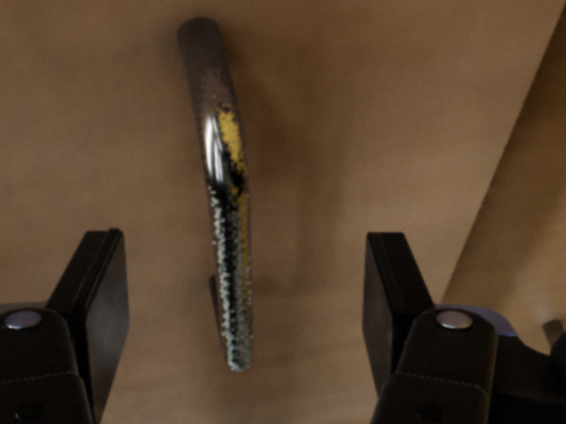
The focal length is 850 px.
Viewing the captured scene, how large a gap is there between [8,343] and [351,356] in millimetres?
222

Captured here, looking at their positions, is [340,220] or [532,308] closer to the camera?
[340,220]

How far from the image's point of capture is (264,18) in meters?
0.157

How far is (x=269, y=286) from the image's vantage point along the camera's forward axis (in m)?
0.254

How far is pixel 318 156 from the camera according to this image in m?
0.200

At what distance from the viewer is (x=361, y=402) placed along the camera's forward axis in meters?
0.374

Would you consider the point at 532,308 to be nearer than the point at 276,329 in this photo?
No

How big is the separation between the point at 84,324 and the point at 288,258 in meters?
0.121

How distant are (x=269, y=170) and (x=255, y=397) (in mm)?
160

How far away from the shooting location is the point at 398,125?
0.196m

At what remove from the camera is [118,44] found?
0.505ft

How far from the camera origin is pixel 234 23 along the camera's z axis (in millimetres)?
156

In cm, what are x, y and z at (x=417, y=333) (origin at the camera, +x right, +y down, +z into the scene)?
(1.8, 1.6, 11.6)

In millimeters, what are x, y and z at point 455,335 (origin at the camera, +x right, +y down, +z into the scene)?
(23, 17, 115)

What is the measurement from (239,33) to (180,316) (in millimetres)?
121

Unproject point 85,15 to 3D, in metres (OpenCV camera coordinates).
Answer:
(-0.034, -0.034, 0.146)

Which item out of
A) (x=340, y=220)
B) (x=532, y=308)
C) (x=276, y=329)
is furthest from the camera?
(x=532, y=308)

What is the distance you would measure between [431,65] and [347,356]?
164 millimetres

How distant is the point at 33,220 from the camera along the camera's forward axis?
19.6 cm

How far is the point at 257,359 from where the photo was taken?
30.3cm

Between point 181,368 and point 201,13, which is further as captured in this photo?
point 181,368

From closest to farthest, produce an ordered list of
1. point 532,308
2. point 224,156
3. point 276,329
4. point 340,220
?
1. point 224,156
2. point 340,220
3. point 276,329
4. point 532,308
